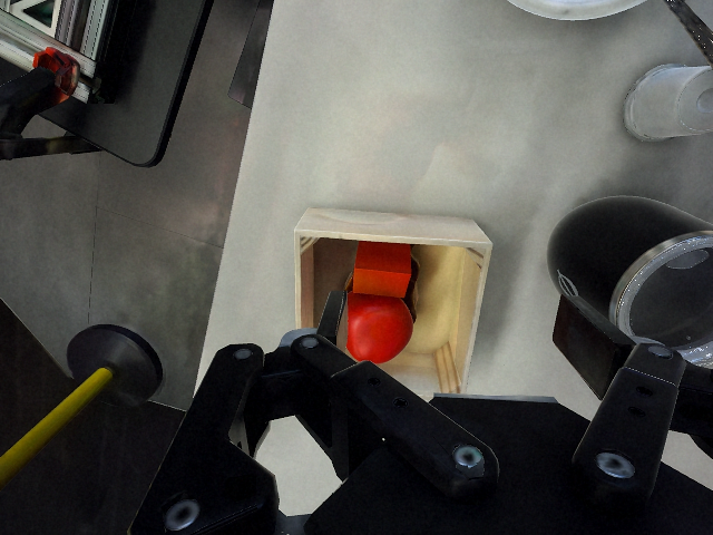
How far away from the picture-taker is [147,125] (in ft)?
1.274

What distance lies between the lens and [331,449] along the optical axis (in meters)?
0.104

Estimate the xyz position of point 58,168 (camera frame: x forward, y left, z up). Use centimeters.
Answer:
(119.4, 93.3, 30.9)

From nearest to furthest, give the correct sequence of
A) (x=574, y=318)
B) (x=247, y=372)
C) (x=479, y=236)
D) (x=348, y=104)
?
(x=247, y=372) < (x=574, y=318) < (x=479, y=236) < (x=348, y=104)

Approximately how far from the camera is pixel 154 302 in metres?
1.349

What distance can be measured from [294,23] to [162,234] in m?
1.155

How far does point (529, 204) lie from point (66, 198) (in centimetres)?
142.7

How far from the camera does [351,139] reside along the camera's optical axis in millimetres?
292

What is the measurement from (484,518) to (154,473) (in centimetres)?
202.1

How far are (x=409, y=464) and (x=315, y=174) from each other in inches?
10.12

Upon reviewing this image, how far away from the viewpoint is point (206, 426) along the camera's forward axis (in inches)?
3.29

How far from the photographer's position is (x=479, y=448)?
72 millimetres

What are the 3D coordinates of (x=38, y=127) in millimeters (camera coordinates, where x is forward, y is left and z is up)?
(1152, 960, 422)

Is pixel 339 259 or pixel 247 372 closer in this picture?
pixel 247 372

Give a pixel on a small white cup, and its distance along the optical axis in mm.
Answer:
(674, 103), 228 mm

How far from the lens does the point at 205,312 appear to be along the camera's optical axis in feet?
4.434

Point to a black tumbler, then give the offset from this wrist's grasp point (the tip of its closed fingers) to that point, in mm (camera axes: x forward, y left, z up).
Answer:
(597, 258), offset (58, -104, 21)

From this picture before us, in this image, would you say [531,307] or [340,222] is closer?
[340,222]

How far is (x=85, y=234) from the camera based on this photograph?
4.167 ft
